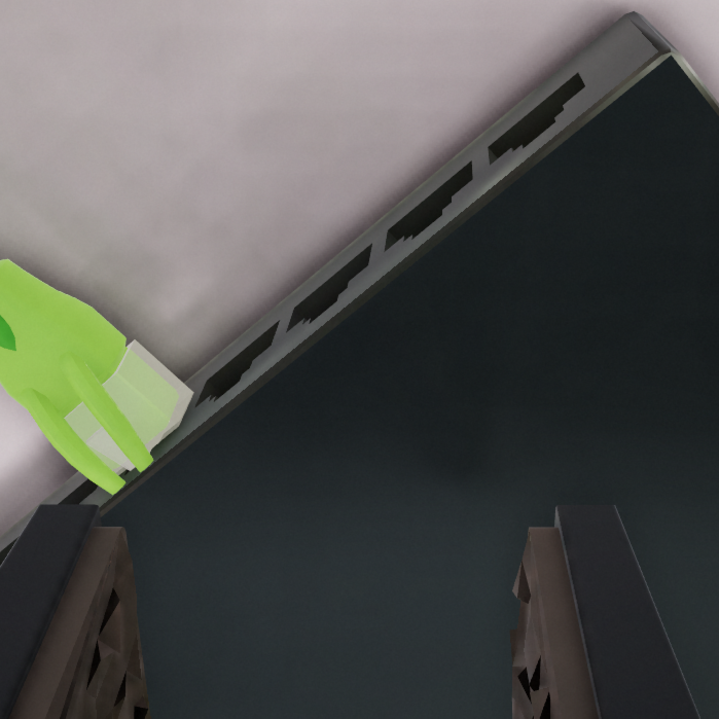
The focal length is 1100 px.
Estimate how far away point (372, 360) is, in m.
0.110
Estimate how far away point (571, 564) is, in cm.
7.0
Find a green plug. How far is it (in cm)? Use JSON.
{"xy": [140, 399], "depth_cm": 11.9}
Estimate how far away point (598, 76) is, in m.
0.105
